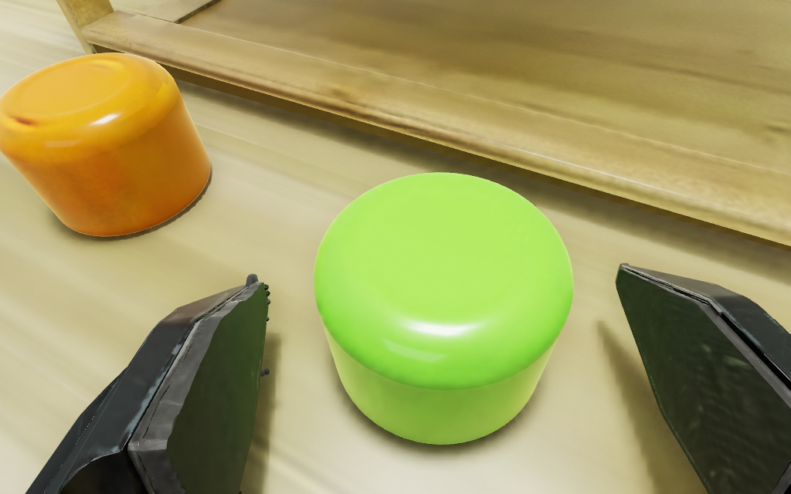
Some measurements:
The orange cylinder located at 141,194 appears at a camera distance of 14 cm.
In the gripper's camera frame, the direction toward the spot at 516,133 is up.
Only counting the approach direction, the spot at 754,152 is forward of the fingertip plane by 4 cm.
The separation between the fingertips and the spot at 456,128 measures 6 cm.
I need to move sideways to line up with the orange cylinder located at 141,194, and the move is 9 cm to the left.
In the gripper's forward direction, the gap from the tips to the spot at 516,133 measures 5 cm.
To aim the arm at the spot at 754,152, jog it 10 cm to the right and 2 cm up.
